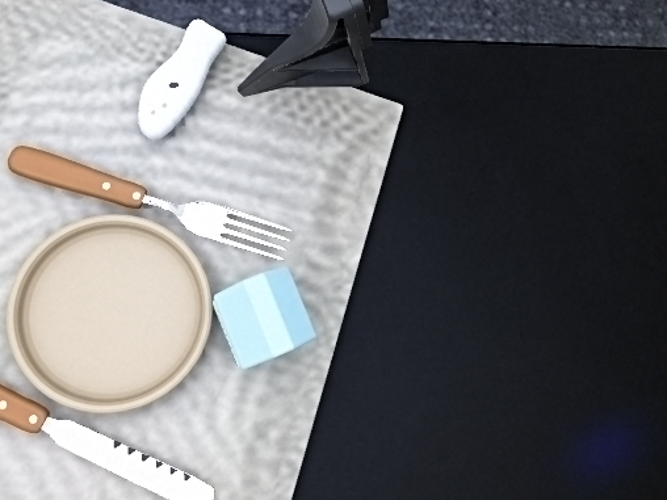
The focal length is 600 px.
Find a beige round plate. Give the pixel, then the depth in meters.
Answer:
(101, 352), 0.376 meters

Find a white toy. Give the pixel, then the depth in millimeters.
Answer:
(187, 79), 407 millimeters

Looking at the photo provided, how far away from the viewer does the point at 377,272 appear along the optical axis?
0.430 m

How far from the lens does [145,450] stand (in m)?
0.377

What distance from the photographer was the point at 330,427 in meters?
0.405

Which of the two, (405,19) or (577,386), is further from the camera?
(405,19)

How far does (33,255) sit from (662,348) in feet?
1.486

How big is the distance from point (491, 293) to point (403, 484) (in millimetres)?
148

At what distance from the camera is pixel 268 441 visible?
0.392 metres

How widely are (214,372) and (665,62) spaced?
44.7cm

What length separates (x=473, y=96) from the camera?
470mm

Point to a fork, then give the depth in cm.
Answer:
(212, 215), 40.7 cm

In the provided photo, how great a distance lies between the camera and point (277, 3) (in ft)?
4.142

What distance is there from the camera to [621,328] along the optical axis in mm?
460

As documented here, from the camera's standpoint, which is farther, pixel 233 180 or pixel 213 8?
pixel 213 8

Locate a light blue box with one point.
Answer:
(275, 314)

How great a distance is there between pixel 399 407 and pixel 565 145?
24.4cm

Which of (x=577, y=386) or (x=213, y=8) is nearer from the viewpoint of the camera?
(x=577, y=386)

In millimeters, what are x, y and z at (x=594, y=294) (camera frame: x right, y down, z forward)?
(197, 34, 461)

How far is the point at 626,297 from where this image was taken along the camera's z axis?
46.6cm

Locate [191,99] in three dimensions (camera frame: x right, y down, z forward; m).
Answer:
(-0.099, -0.105, 0.409)

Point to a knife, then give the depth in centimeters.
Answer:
(7, 404), 35.6 centimeters
